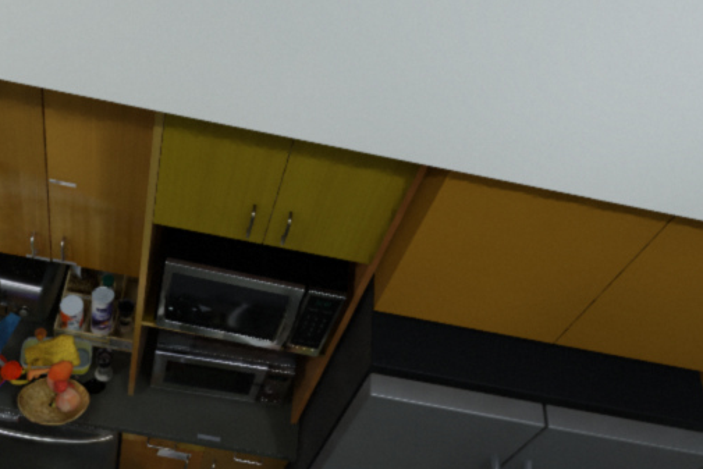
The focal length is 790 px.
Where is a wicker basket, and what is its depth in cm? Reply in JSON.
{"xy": [38, 409], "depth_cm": 265.6}
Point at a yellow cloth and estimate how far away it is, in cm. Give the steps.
Position in the image: (59, 348)
Opposite edges: (25, 354), (77, 349)
Apparent size = √((77 - 25)² + (354 - 349)²) = 52 px
Physical size ≈ 17.7 cm
Distance from the camera = focal length × physical size / apparent size = 790 × 17.7 / 52 = 268.9 cm
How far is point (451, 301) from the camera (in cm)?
192.2
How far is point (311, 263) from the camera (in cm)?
215.7
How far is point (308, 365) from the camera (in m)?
2.665
